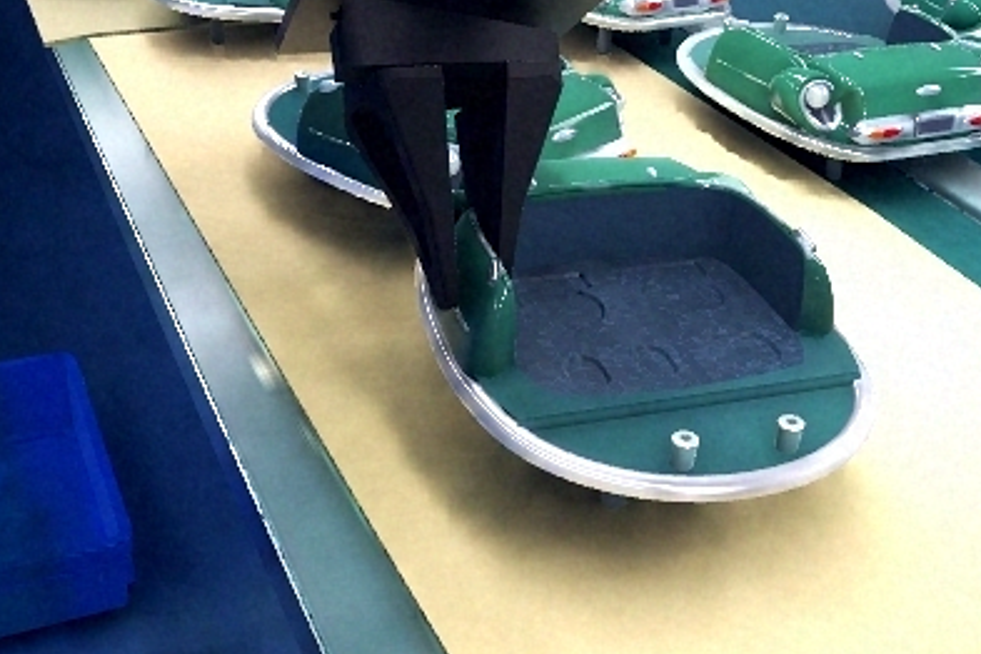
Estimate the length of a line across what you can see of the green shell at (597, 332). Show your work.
Real size ≈ 14.3 cm
Edge pixels: (429, 344), (833, 317)
Size in the image = sqrt((833 - 429)^2 + (344 - 317)^2) = 405 px
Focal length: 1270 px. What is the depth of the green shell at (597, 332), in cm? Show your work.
Depth = focal length * real size / size in the image = 1270 * 14.3 / 405 = 44.8 cm
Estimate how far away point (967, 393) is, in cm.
51.7
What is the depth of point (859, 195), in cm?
67.3
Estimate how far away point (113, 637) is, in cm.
136.3
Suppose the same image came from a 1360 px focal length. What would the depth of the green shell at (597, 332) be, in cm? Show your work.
Depth = focal length * real size / size in the image = 1360 * 14.3 / 405 = 48.0 cm
